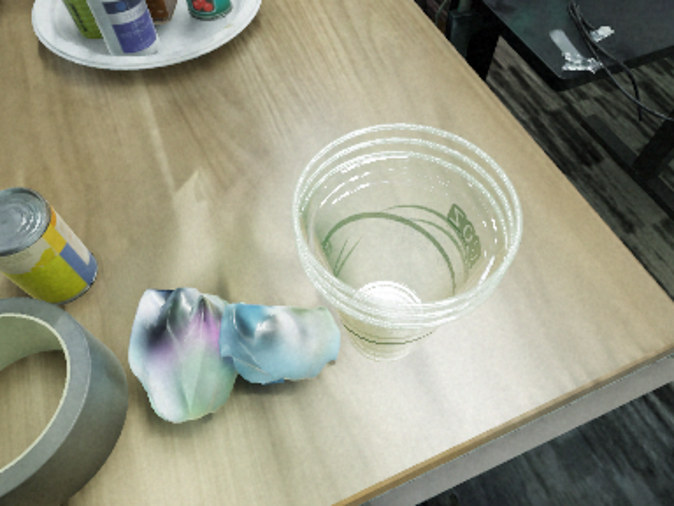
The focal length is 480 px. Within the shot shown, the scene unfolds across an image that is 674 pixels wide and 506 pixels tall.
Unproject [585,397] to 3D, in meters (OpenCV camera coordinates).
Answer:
(0.153, 0.089, 0.290)

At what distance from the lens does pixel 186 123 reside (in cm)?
40.3

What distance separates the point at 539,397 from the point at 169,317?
21.5 centimetres

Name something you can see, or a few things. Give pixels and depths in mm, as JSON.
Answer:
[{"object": "white plate", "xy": [51, 25], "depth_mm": 445}, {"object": "clear plastic cup", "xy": [372, 216], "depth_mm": 257}, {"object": "small food can", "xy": [55, 252], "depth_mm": 283}]

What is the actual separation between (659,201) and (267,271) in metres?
1.783

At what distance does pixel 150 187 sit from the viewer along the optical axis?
36.7 cm

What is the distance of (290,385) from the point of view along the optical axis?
28.5cm

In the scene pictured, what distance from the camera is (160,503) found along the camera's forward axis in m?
0.253

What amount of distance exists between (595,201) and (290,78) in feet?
5.217

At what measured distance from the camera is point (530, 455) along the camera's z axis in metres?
1.248

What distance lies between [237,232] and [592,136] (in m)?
1.885

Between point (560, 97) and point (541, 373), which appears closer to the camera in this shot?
point (541, 373)

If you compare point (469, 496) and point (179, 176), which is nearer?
point (179, 176)

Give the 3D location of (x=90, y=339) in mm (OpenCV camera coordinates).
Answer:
(-130, 46, 255)

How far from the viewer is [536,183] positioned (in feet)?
1.196

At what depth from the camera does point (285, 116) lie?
1.332 ft

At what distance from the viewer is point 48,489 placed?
0.763ft

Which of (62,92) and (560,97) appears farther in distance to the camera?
(560,97)
